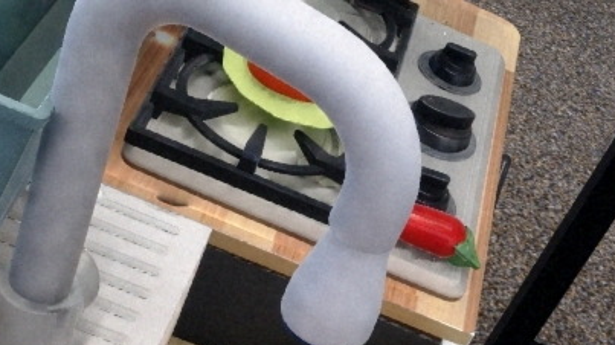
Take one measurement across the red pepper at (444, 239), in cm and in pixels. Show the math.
Real size ~ 2.5 cm
Endpoints: (437, 256), (456, 217)
Size in the image = sqrt((456 - 437)**2 + (256 - 217)**2) = 43 px
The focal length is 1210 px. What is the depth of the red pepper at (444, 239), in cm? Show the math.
Depth = focal length * real size / size in the image = 1210 * 2.5 / 43 = 70.3 cm
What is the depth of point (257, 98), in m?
0.711
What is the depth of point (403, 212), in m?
0.412
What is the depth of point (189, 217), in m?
0.676
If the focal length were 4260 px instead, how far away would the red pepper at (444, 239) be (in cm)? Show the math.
Depth = focal length * real size / size in the image = 4260 * 2.5 / 43 = 247.7 cm
